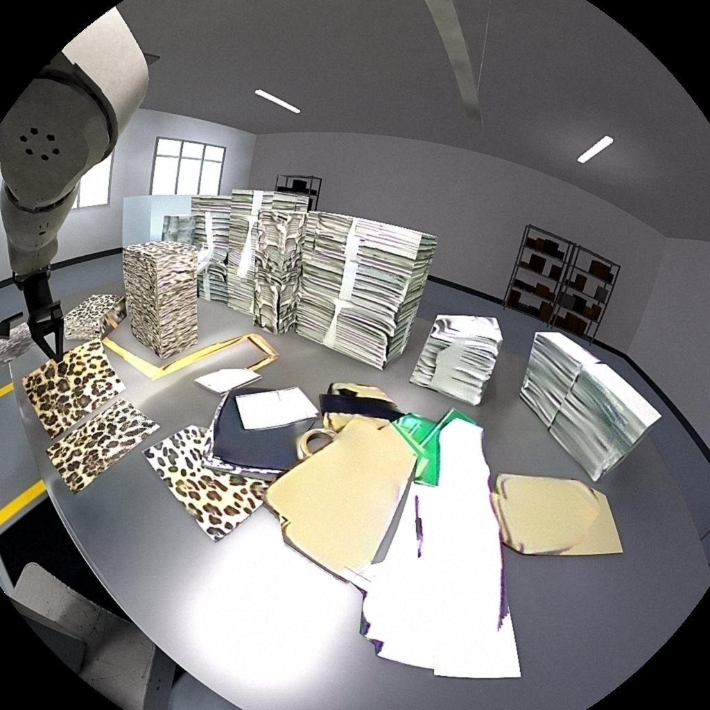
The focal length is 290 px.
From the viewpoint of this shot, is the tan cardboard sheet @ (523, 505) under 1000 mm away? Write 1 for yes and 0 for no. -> 1
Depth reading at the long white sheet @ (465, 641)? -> 198 mm.
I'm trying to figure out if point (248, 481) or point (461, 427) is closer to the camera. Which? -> Point (248, 481).
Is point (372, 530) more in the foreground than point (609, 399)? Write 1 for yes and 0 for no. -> 1
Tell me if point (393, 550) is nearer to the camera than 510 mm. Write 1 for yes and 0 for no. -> 1
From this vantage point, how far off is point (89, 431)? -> 339 mm.
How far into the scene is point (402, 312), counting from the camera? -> 665 mm.
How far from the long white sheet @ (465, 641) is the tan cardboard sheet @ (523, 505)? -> 262 mm.
